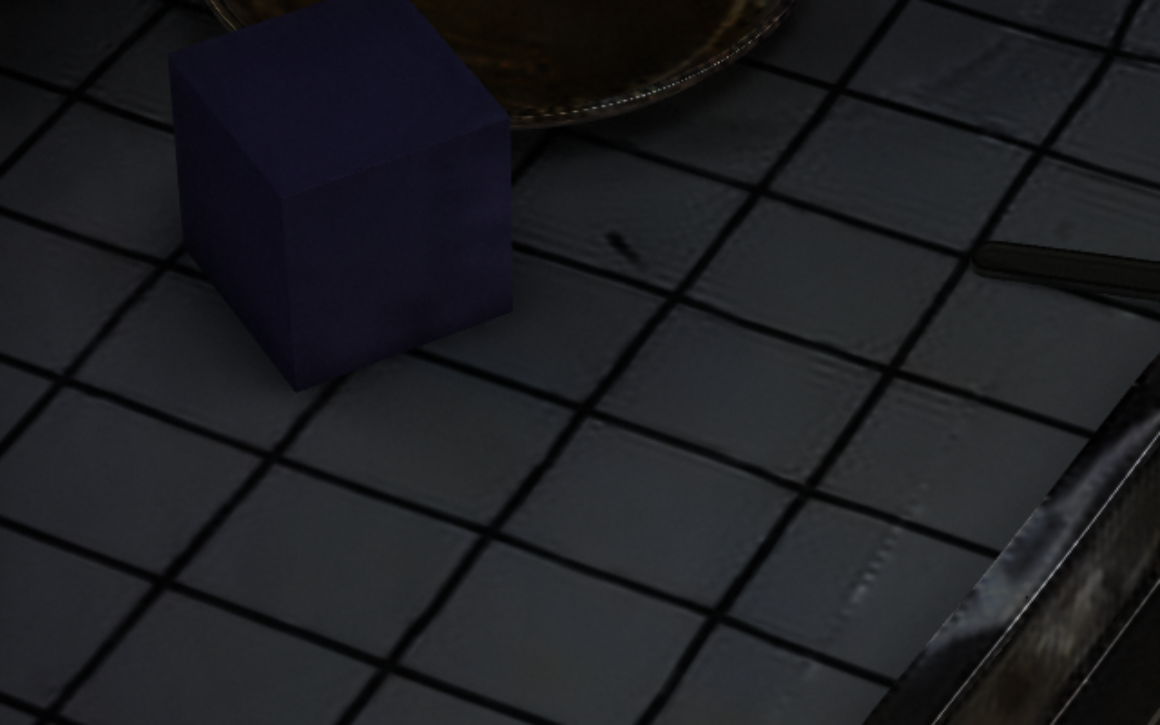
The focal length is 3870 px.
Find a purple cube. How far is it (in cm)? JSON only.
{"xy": [345, 111], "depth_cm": 76.0}
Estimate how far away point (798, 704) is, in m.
0.716
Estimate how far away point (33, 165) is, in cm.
82.7
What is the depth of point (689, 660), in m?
0.723
